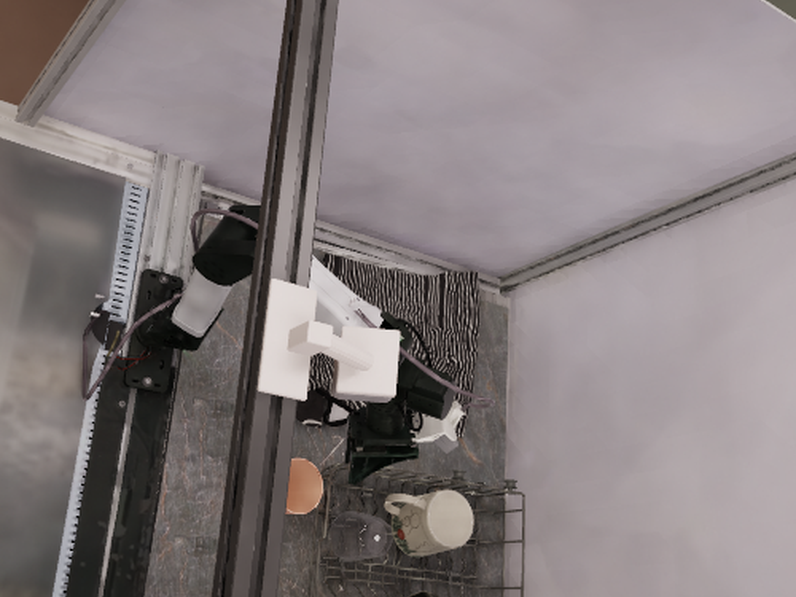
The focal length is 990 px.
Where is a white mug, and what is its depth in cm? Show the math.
Pixel: (425, 524)
Opposite edges: (427, 493), (431, 553)
Size in the image = sqrt((431 - 427)**2 + (553 - 493)**2) = 60 px
Physical size ~ 10.5 cm
Depth = focal length * physical size / size in the image = 990 * 10.5 / 60 = 173.2 cm
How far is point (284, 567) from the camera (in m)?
1.65
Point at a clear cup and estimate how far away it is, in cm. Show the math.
Pixel: (376, 532)
Opposite edges: (360, 512), (360, 559)
Size in the image = 559 - 512 = 47 px
Physical size ~ 7.8 cm
Depth = focal length * physical size / size in the image = 990 * 7.8 / 47 = 164.3 cm
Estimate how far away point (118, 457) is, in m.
1.53
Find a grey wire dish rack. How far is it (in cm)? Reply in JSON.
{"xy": [328, 478], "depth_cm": 169.1}
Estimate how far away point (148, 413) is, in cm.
157.9
